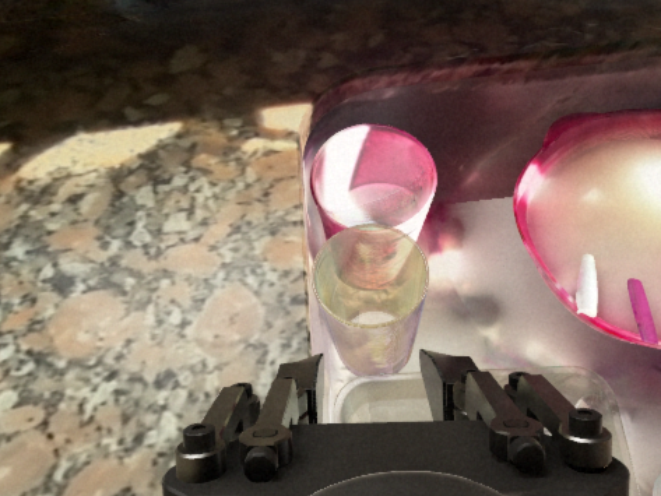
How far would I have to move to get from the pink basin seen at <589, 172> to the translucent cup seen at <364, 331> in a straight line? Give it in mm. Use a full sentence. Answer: Measured point to point, the pink basin seen at <589, 172> and the translucent cup seen at <364, 331> are 226 mm apart.
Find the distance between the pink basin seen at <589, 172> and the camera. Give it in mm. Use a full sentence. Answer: From the lens, the pink basin seen at <589, 172> is about 454 mm away.
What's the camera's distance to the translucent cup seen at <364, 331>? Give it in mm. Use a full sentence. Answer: The translucent cup seen at <364, 331> is at a depth of 350 mm.
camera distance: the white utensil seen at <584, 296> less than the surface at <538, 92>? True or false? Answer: True
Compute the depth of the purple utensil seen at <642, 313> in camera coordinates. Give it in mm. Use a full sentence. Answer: The purple utensil seen at <642, 313> lies at roughly 380 mm from the camera.
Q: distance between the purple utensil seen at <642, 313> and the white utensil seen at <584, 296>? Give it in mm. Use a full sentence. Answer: The straight-line distance between the purple utensil seen at <642, 313> and the white utensil seen at <584, 296> is 35 mm.
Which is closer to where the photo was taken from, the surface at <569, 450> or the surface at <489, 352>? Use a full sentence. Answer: Comparing how far the surface at <569, 450> and the surface at <489, 352> are from the camera, the nearer is the surface at <569, 450>.
